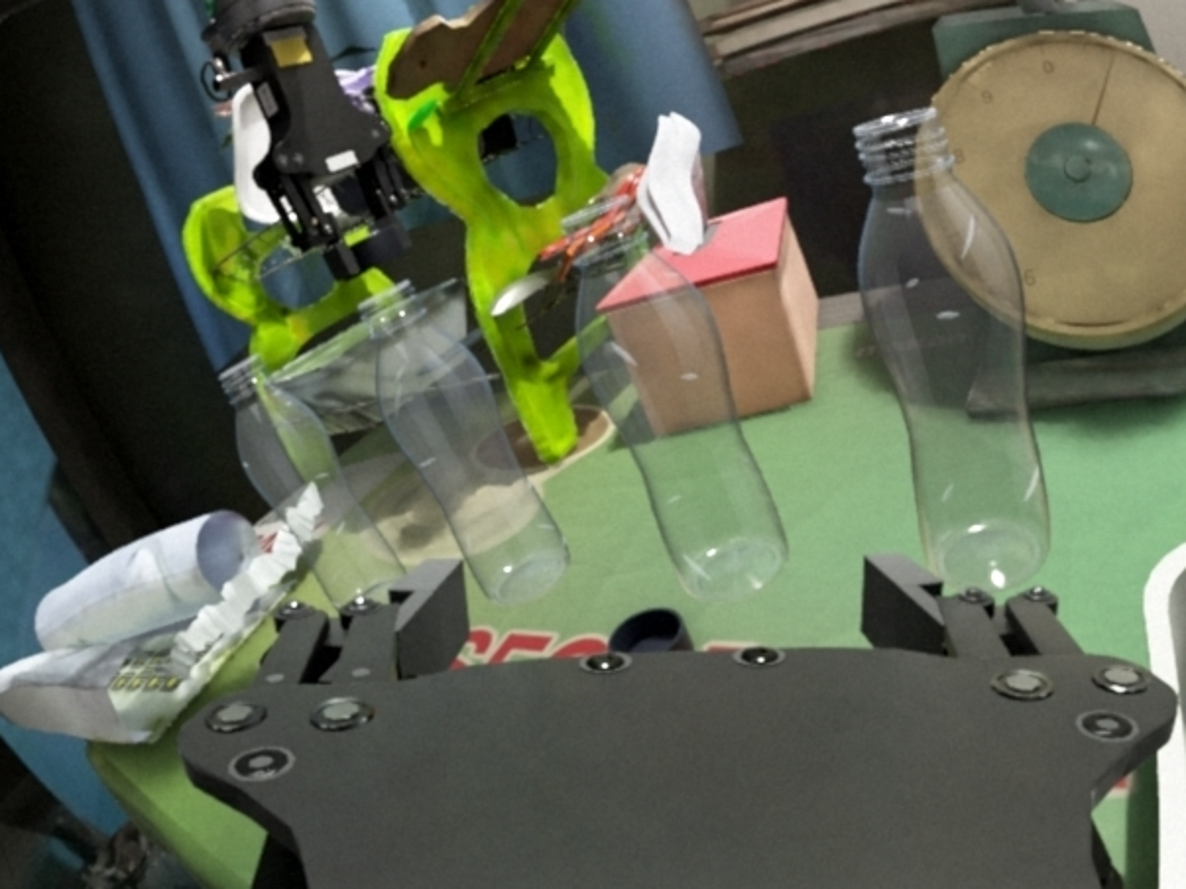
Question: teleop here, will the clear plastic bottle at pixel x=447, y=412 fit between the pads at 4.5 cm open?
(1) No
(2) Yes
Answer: 1

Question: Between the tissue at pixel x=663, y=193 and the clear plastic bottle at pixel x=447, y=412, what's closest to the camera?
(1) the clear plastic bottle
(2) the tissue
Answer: 1

